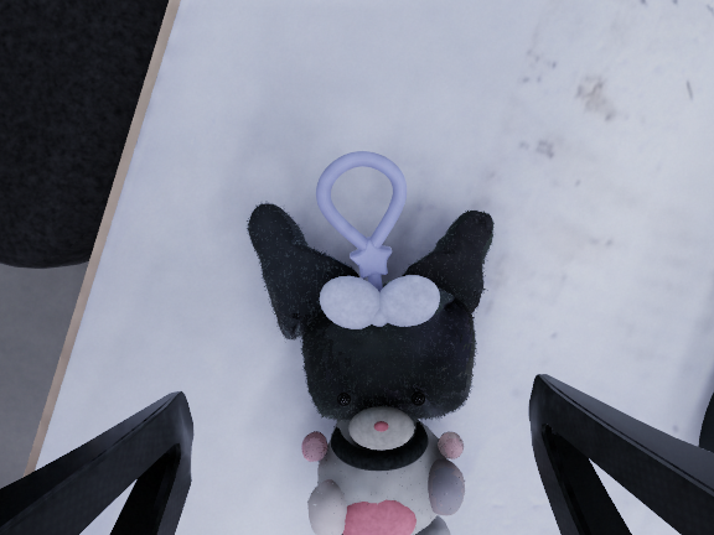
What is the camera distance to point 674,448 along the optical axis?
59 millimetres

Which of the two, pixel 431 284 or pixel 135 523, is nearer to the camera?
pixel 135 523

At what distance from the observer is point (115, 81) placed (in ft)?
1.160

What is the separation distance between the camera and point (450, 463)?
132 millimetres

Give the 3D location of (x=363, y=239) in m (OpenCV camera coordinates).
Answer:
(0.003, -0.008, 0.116)

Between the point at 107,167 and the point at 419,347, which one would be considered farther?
the point at 107,167

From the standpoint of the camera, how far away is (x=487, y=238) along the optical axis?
0.449 ft

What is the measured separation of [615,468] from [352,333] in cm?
7.5

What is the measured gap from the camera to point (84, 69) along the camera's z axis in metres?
0.350

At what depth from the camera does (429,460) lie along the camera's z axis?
0.134m

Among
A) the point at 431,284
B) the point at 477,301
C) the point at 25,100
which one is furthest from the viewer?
the point at 25,100

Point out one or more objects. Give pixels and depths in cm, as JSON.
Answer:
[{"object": "plush toy", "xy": [371, 484], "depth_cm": 12.8}]

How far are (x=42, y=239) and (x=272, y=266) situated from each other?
1.163 ft

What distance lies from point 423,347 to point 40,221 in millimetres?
401

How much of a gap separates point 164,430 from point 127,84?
1.237 feet

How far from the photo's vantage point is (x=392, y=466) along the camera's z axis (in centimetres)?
12.4

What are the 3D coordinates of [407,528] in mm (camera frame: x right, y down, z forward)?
(18, 89, 127)

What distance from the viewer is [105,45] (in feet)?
1.144
